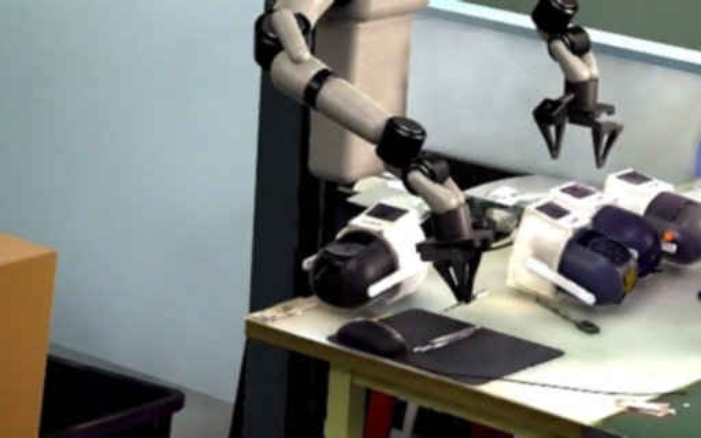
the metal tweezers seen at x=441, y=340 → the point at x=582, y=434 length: 36 centimeters
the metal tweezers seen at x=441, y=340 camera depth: 413 centimeters
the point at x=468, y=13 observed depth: 547 centimeters
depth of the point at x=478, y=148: 551 centimeters
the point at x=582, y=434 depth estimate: 385 centimeters
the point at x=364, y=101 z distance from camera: 417 centimeters
